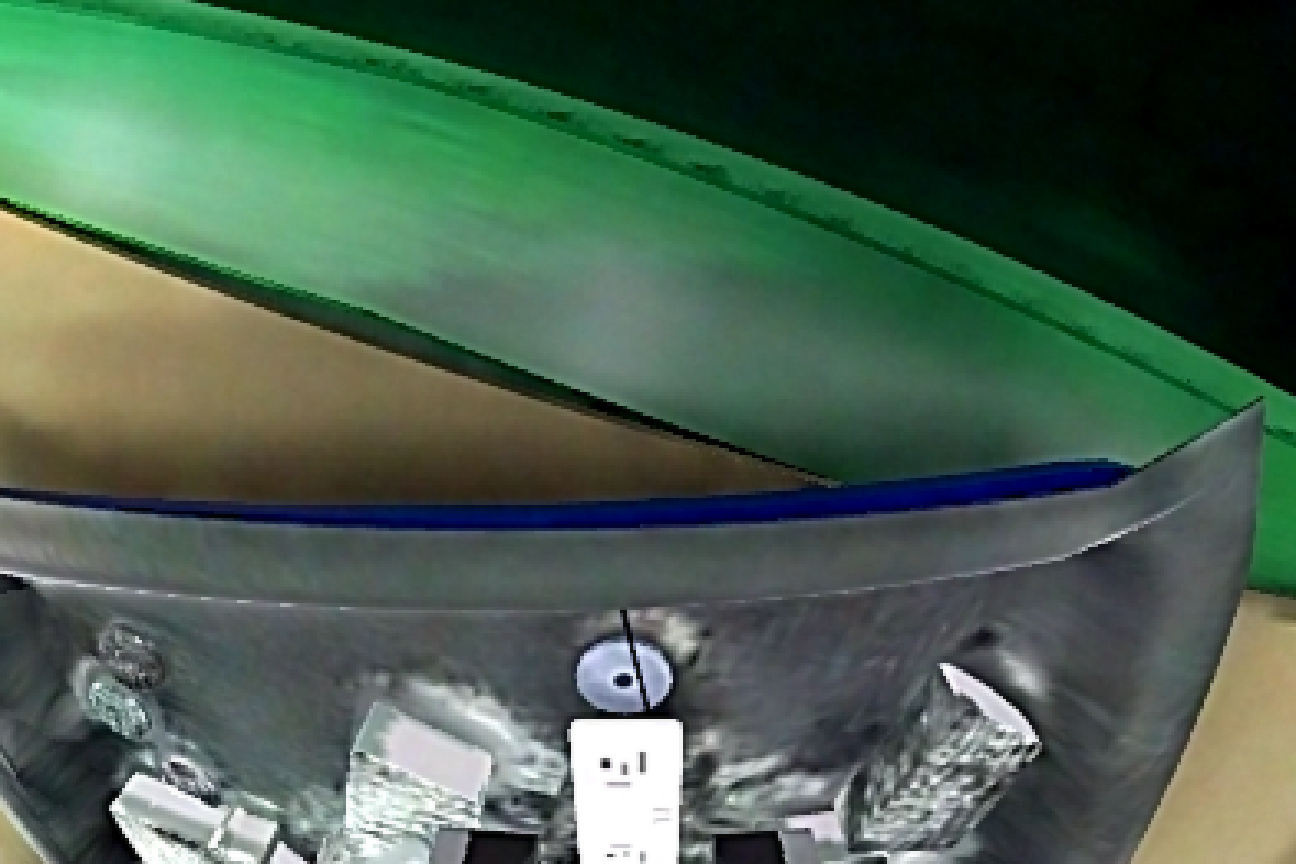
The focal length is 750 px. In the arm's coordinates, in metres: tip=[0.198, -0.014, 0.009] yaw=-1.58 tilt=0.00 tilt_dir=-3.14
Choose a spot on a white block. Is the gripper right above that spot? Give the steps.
White block: at (608, 776)
Where the gripper would land: (626, 788)
Error right in the picture ~ -0.003 m
Error up in the picture ~ 0.002 m
Picture right, in the arm's axes = (cos(yaw), sin(yaw)) = (cos(-1.58), sin(-1.58)) = (-0.009, -1.000)
Picture up, in the arm's axes = (-sin(yaw), cos(yaw)) = (1.000, -0.009)
Move = error right * picture right + error up * picture up = -0.003 * (-0.009, -1.000) + 0.002 * (1.000, -0.009) = (0.002, 0.003) m
New position = tip + move = (0.198, -0.014) + (0.002, 0.003) = (0.200, -0.011) m
Length of the move = sqrt(0.002**2 + 0.003**2) = 0.004 m
Lined up (within 0.02 m)? 0.004 < 0.02, so yes
